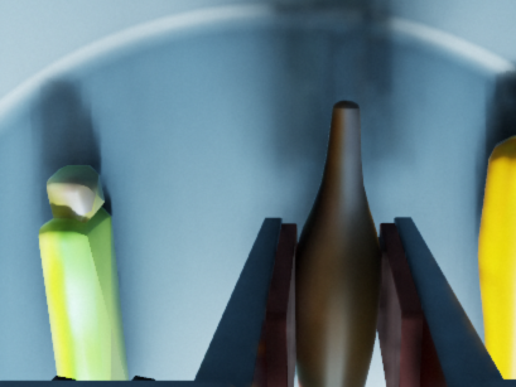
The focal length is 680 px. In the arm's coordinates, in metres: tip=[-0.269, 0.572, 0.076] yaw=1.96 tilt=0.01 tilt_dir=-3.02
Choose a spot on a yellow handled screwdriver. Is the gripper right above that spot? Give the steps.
Yellow handled screwdriver: at (512, 231)
Going straight down, the gripper lands at: (335, 235)
Offset right in the image ≈ 0.038 m
Offset up in the image ≈ 0.007 m
Image right, in the arm's axes = (cos(yaw), sin(yaw)) = (cos(1.96), sin(1.96)) = (-0.379, 0.925)
Image up, in the arm's axes = (-sin(yaw), cos(yaw)) = (-0.925, -0.379)
Move = offset right × image right + offset up × image up = 0.038 × (-0.379, 0.925) + 0.007 × (-0.925, -0.379) = (-0.021, 0.032) m
Target = tip + move = (-0.269, 0.572) + (-0.021, 0.032) = (-0.290, 0.604) m
Length of the move = √((-0.021)² + 0.032²) = 0.038 m
Lined up (within 0.02 m)? 0.038 ≥ 0.02, so no
